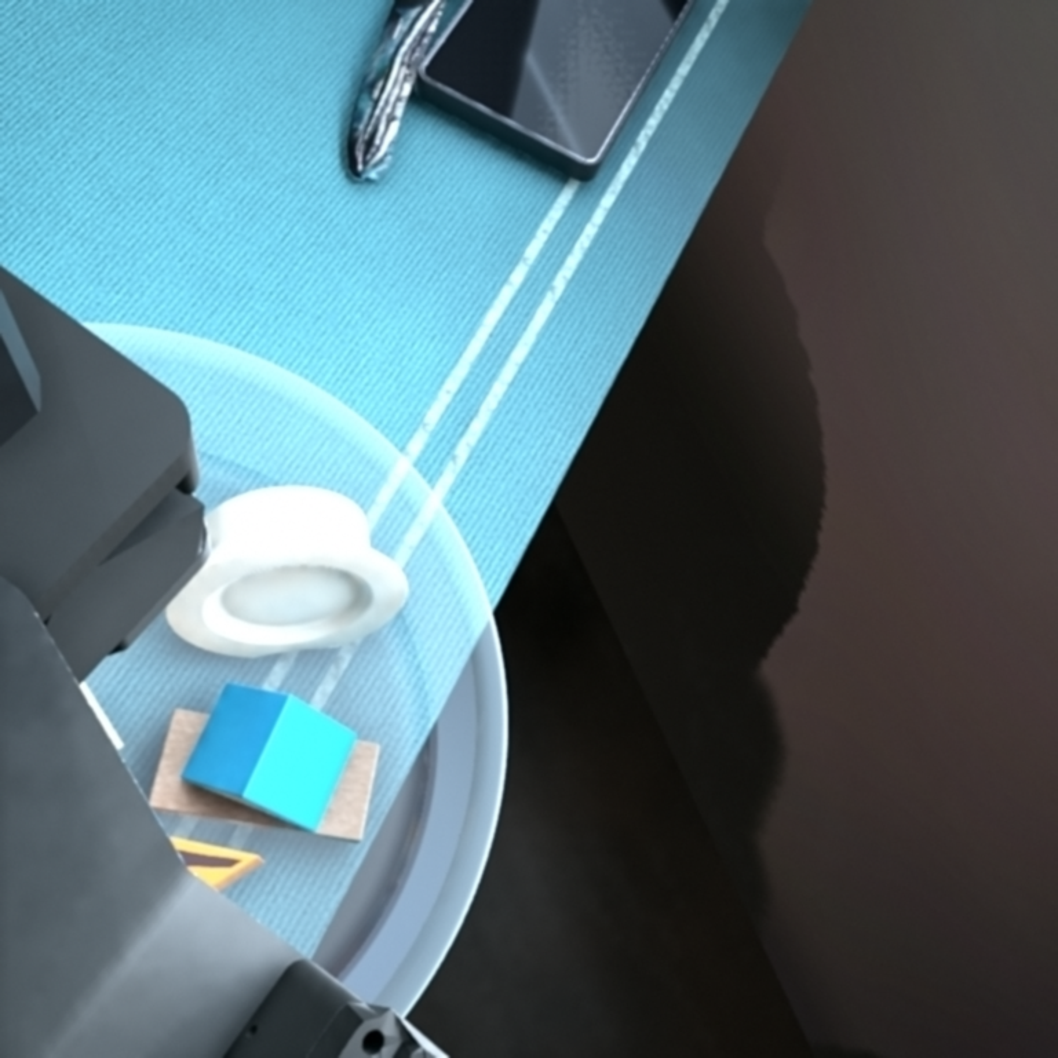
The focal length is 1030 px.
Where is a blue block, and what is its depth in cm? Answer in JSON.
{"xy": [267, 770], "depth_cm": 27.1}
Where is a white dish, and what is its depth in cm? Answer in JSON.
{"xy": [305, 576], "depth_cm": 28.5}
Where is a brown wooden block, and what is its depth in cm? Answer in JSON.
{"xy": [189, 728], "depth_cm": 28.8}
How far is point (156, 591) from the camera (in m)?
0.14
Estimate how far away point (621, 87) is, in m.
0.41
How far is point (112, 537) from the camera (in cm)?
11.3
